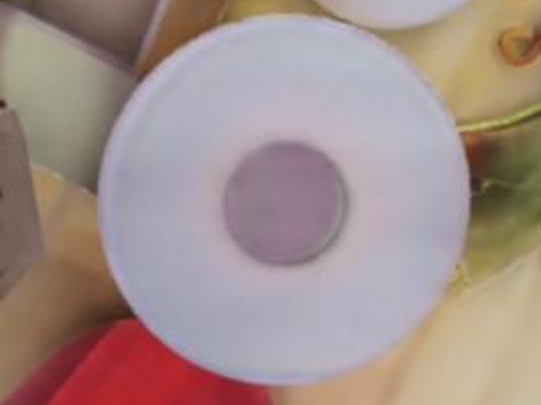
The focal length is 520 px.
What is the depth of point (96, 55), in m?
0.11
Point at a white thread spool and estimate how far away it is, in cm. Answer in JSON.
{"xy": [210, 216], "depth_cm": 8.3}
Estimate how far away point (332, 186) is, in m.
0.09
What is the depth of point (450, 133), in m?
0.08
